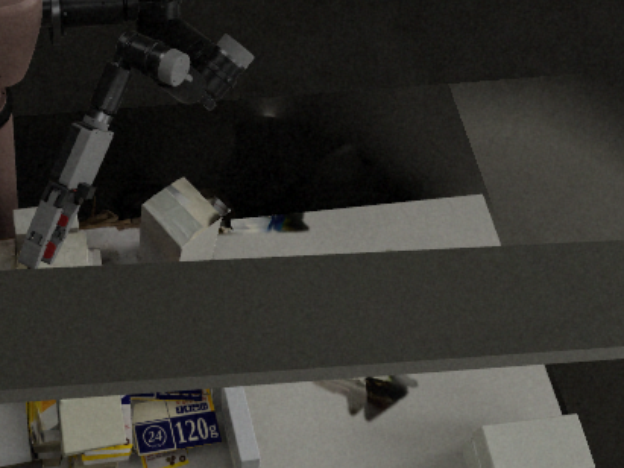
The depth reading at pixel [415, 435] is 2.26 metres.
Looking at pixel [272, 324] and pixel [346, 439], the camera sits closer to pixel [272, 324].
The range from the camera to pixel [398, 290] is 1.03 metres.
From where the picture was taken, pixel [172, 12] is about 2.08 metres away.
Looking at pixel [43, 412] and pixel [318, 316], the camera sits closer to pixel [318, 316].
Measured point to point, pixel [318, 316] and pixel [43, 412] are 1.06 metres apart.
